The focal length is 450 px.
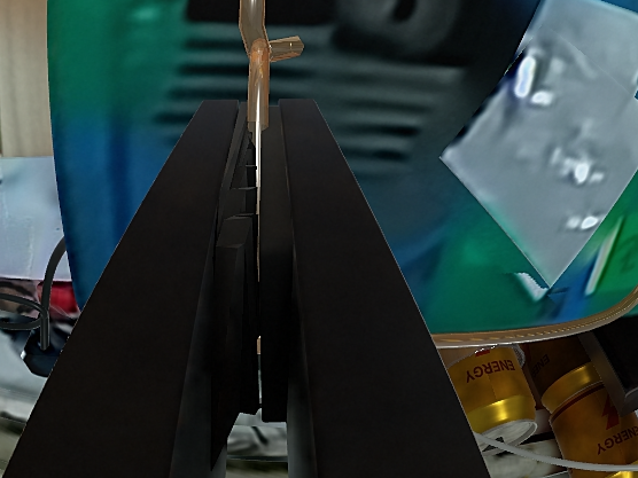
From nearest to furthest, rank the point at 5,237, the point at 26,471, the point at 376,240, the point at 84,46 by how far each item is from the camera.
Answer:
the point at 26,471 → the point at 376,240 → the point at 84,46 → the point at 5,237

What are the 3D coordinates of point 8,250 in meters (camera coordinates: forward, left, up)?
(0.261, 0.212, -0.014)

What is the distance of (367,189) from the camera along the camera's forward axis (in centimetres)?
11.4

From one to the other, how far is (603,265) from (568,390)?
0.22 meters

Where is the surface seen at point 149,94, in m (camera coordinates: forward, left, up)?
(0.096, 0.039, 0.033)

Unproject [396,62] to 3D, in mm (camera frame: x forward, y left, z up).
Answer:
(100, -19, 41)

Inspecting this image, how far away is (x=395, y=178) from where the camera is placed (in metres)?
0.11

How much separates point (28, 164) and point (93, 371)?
0.836 ft

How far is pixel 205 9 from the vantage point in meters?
0.09

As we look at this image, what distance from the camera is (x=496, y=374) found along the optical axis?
29.3 cm

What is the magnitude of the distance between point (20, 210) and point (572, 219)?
11.39 inches

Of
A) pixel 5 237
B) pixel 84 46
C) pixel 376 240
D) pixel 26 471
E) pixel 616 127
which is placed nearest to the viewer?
pixel 26 471

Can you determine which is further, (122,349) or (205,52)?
(205,52)

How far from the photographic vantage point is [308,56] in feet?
0.32

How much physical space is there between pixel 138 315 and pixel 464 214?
10.7cm

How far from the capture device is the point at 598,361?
27.2cm

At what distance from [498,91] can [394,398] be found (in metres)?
0.10

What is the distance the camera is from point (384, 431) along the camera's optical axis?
2.2 cm

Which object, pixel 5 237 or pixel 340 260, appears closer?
pixel 340 260

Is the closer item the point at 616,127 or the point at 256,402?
the point at 256,402

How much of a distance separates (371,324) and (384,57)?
3.36 inches

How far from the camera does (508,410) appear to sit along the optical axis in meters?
0.27

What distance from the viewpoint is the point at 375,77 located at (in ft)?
0.33
